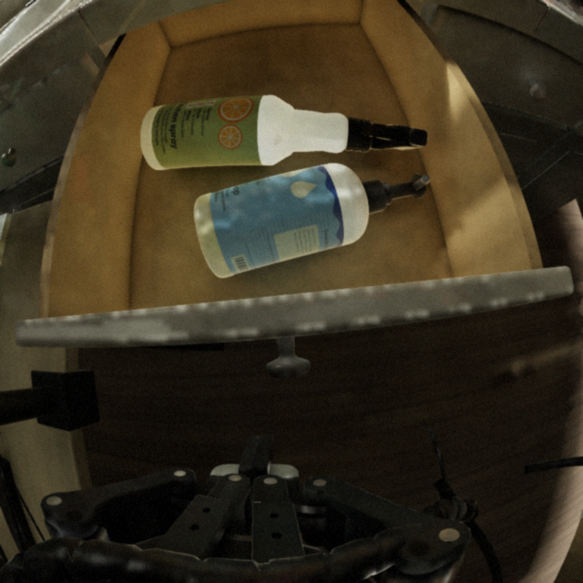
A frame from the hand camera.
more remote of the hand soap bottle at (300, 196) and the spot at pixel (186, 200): The spot at pixel (186, 200)
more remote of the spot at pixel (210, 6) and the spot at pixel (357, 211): The spot at pixel (210, 6)
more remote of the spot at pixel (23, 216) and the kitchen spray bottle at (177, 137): The spot at pixel (23, 216)
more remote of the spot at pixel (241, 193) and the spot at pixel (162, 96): The spot at pixel (162, 96)
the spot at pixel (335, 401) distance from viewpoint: 91.8 cm
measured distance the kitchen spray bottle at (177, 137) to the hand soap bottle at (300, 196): 12.9 cm
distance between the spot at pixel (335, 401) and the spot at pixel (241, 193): 87.5 cm
